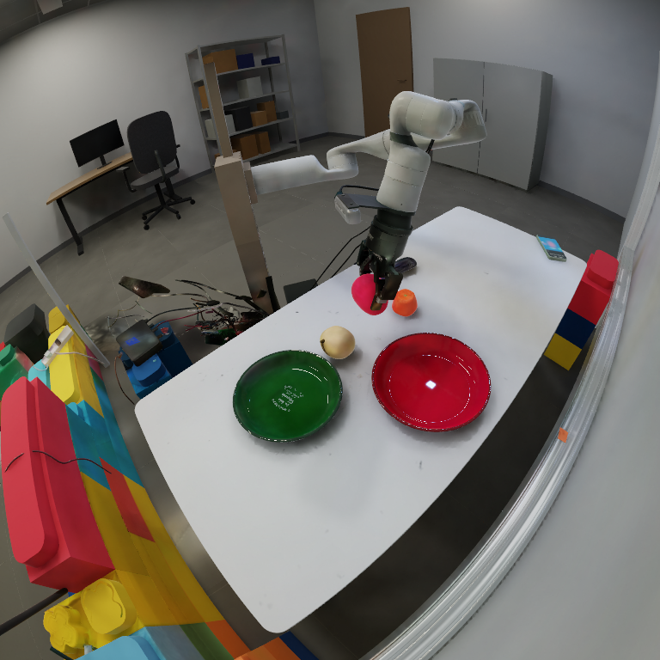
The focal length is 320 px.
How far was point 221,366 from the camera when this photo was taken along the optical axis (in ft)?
2.443

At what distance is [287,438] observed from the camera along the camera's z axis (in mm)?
577

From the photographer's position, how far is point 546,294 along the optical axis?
0.818 metres

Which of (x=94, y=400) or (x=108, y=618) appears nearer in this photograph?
(x=108, y=618)

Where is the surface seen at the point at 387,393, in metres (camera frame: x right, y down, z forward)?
(0.117, 0.129, 0.649)

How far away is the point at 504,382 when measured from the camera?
632mm

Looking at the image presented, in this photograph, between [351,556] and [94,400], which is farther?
[94,400]

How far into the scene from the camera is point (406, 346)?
0.713m

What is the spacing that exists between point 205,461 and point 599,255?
5.254ft

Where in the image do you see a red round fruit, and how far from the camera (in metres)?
(368,289), 0.638 metres

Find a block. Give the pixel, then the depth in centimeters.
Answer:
(129, 469), 102.9 centimeters

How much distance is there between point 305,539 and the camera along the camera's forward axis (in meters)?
0.458

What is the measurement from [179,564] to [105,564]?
428 millimetres

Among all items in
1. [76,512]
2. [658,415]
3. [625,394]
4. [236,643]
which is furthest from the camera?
[236,643]

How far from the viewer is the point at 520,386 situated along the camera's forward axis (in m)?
0.619

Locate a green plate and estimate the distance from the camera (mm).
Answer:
(273, 382), 695 mm

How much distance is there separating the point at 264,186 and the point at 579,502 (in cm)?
105.1

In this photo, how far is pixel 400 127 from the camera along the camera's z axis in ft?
1.466

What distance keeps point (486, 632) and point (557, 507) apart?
0.272m

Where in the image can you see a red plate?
(430, 385)

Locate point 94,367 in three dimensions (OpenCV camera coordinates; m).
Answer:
(-1.270, 0.201, 1.421)
